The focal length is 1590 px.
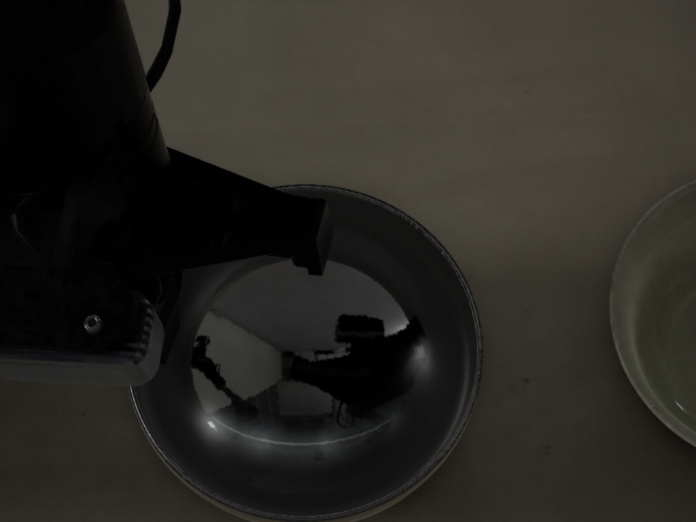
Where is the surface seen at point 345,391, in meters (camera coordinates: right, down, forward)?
(-0.001, 0.054, 0.663)

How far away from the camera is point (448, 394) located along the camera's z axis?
636mm

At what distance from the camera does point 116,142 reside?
1.691 ft

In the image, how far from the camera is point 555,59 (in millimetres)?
732

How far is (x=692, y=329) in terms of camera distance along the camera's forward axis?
2.215 feet

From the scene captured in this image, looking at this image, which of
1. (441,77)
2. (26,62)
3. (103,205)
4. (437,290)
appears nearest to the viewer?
(26,62)

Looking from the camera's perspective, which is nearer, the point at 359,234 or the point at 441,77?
the point at 359,234

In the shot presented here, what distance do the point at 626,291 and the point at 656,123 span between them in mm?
113

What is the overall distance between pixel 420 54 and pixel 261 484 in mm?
220

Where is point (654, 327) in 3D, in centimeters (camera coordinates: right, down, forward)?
(13.0, 2.8, 67.3)

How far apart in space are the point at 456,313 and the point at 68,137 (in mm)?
195

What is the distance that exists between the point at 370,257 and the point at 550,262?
87mm

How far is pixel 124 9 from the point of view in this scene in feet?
1.64

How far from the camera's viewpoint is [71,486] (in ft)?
2.15

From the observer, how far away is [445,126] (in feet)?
2.36

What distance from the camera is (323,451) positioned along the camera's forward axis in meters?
0.65

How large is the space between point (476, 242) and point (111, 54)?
0.814ft

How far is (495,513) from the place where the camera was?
2.142 ft

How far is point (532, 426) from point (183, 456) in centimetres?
14.9

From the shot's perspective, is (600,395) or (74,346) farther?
(600,395)

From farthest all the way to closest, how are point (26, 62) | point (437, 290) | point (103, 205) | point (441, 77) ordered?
point (441, 77), point (437, 290), point (103, 205), point (26, 62)

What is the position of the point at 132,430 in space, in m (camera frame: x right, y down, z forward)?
(-0.090, 0.071, 0.665)

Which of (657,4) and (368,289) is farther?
(657,4)
